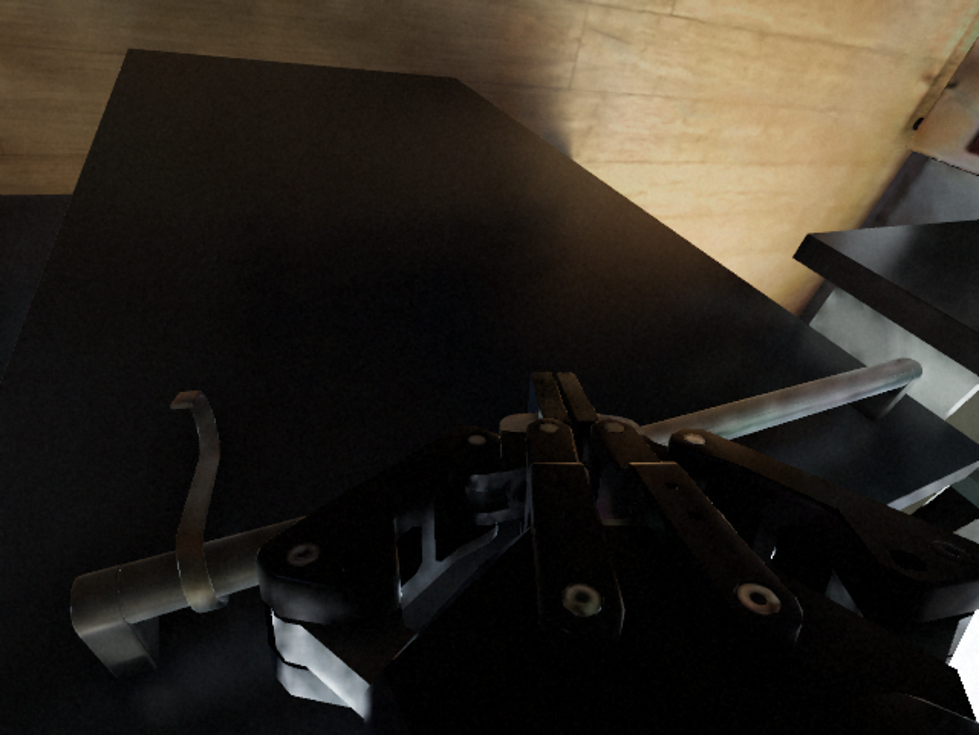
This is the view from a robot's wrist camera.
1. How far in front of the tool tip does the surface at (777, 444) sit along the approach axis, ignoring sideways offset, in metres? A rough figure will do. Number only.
0.04
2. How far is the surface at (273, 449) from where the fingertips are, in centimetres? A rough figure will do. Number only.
10
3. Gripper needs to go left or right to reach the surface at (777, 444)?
right
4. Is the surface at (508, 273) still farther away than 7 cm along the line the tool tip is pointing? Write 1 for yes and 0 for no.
1
